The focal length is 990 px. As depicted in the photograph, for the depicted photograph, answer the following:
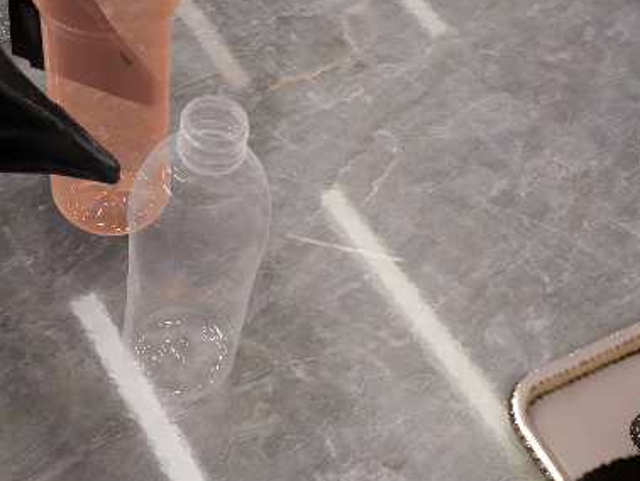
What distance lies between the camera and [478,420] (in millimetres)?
515

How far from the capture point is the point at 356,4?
2.308 ft

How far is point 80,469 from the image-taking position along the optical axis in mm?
458

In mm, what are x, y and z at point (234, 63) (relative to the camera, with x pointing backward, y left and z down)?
(-642, 55, -114)

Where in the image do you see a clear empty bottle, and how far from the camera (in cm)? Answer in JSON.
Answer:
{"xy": [227, 192], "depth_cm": 38.0}

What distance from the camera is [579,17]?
2.451 ft

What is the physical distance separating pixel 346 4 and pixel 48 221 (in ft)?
0.92

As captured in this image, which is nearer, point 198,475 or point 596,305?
point 198,475

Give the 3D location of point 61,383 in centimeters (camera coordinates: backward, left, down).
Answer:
(-48.3, 12.6, 7.0)

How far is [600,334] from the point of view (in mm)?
566

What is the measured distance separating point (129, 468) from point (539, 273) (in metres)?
0.27

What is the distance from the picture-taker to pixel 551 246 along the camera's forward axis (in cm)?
60.0

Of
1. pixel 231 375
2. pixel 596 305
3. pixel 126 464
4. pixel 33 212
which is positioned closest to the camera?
pixel 126 464

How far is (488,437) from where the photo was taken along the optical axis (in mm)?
510

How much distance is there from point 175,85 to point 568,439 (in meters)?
0.32

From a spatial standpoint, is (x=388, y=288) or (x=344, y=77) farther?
(x=344, y=77)

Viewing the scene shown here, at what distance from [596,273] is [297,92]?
220mm

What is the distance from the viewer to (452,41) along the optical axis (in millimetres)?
700
